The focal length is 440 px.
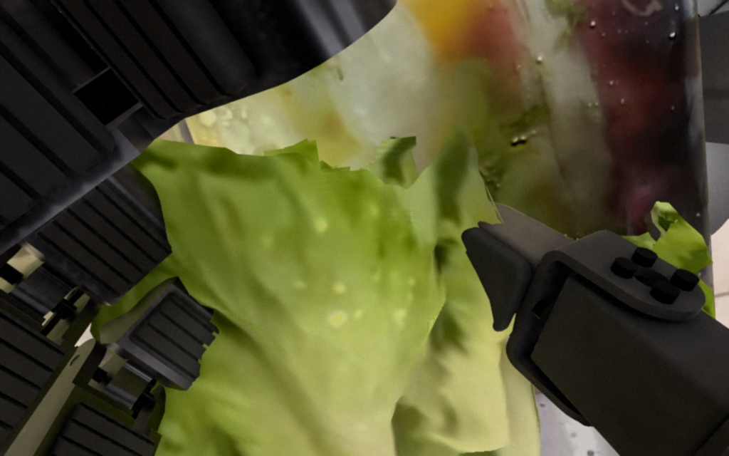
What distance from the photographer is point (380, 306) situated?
0.295 feet

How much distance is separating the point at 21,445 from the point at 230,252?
0.187 ft

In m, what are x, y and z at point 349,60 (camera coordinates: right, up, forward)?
(-0.008, 0.097, 0.254)

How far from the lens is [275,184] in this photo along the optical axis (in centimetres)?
9.3

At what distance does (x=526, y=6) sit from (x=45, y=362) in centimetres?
27.2

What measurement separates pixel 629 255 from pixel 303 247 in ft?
0.207

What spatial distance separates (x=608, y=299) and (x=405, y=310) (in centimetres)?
3.8

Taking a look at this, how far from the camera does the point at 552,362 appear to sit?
90 millimetres

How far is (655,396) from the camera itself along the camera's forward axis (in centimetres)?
7.0

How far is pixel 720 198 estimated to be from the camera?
793 millimetres

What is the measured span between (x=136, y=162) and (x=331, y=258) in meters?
0.057

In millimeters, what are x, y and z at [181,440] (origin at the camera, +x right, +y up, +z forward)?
(-47, -54, 111)

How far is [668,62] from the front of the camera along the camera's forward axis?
0.260 m

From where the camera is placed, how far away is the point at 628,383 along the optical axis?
0.245 feet

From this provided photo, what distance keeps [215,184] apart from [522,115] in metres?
0.221

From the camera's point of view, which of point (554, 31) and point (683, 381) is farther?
point (554, 31)

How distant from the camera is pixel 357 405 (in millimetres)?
94

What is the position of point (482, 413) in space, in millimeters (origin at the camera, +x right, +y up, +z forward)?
(26, -40, 95)

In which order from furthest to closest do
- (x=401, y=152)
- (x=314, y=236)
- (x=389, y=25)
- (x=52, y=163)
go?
(x=389, y=25) → (x=401, y=152) → (x=314, y=236) → (x=52, y=163)

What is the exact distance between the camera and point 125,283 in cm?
9.7

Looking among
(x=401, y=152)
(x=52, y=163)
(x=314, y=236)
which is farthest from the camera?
(x=401, y=152)

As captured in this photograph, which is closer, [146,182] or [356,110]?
[146,182]

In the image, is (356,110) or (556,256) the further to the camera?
(356,110)
